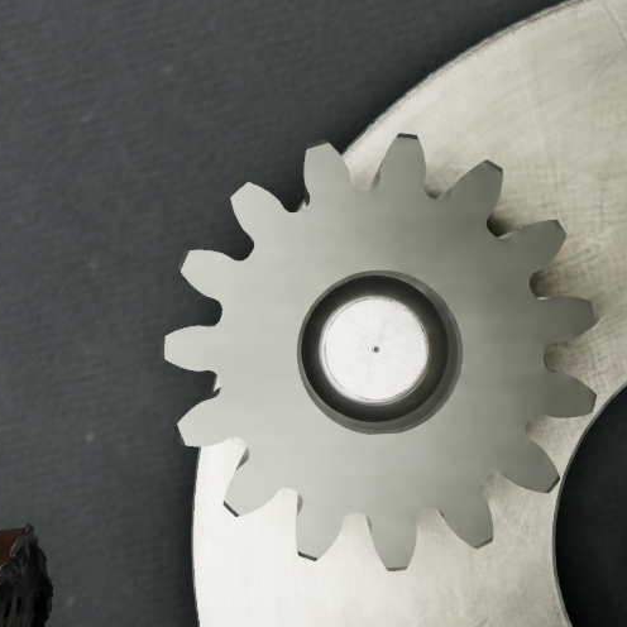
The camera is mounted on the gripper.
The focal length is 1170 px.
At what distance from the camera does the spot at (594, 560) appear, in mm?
148 millimetres
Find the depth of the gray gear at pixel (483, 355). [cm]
11.3 centimetres
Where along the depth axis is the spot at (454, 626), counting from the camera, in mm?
140 millimetres
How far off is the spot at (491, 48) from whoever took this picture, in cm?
14.0 centimetres
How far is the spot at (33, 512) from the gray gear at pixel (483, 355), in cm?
6.6 centimetres
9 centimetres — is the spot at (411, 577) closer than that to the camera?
no
